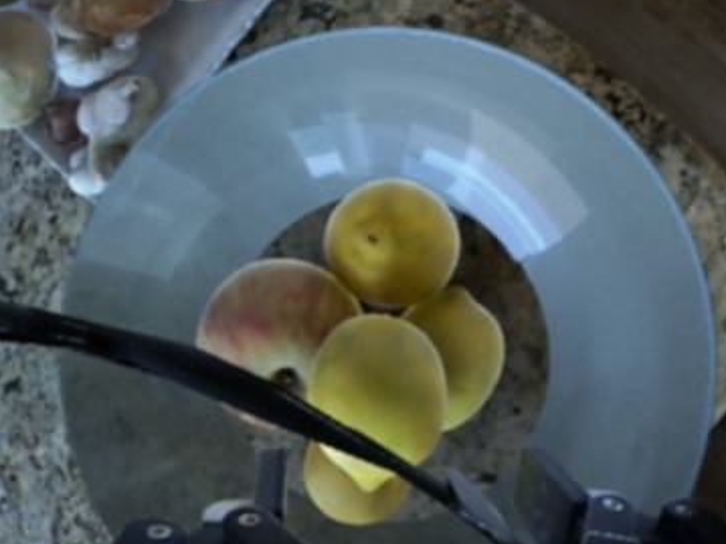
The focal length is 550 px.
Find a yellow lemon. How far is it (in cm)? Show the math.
Location: (369, 239)
Opposite edges: (345, 198), (438, 291)
Size in pixels = sqrt((438 - 345)^2 + (291 - 198)^2) = 132 px
Actual size: about 5.9 cm
Distance = focal length * actual size / size in pixels = 550 * 5.9 / 132 = 24.6 cm
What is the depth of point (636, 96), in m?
0.251
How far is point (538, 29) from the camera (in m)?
0.267
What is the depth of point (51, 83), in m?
0.336
